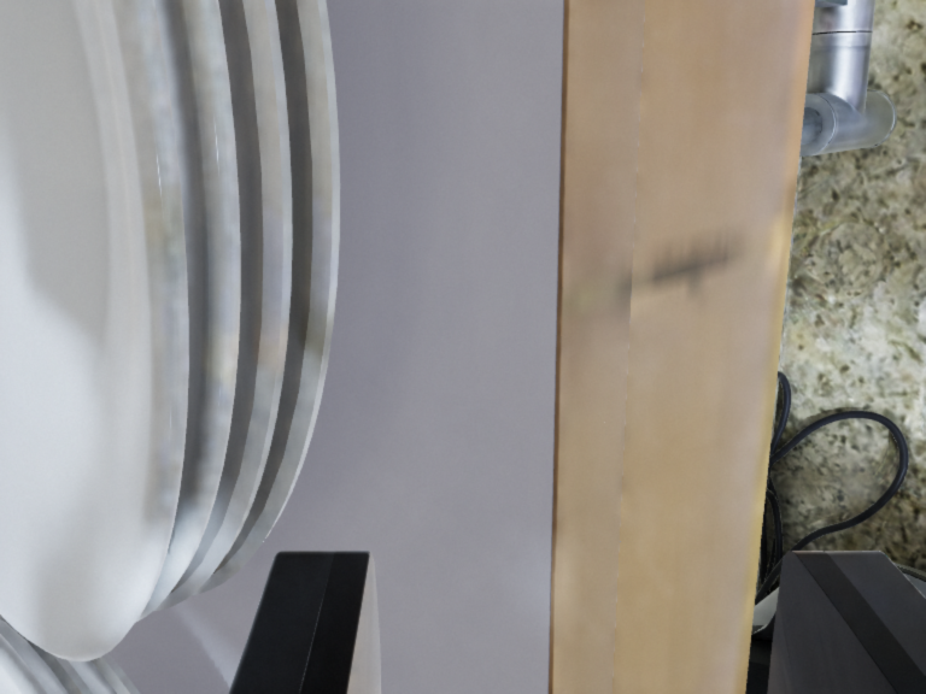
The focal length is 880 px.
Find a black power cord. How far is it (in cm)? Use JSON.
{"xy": [773, 571], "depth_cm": 83.2}
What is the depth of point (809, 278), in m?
0.772
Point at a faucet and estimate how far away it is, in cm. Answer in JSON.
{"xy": [840, 80], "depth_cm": 64.0}
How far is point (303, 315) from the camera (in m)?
0.127
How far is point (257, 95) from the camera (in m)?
0.109
